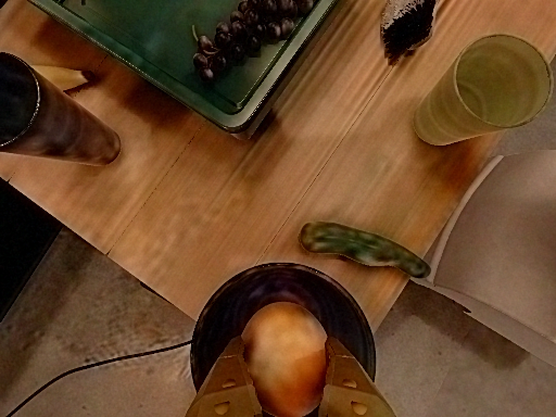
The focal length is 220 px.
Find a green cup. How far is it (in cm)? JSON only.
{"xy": [506, 86], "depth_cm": 21.2}
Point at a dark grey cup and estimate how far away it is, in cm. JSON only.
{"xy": [72, 133], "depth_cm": 18.9}
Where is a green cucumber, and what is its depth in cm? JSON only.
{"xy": [369, 250], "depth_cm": 21.6}
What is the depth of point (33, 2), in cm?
18.9
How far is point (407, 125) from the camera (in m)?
0.260
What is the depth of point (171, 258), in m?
0.250
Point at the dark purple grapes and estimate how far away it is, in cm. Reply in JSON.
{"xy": [258, 14], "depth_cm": 25.0}
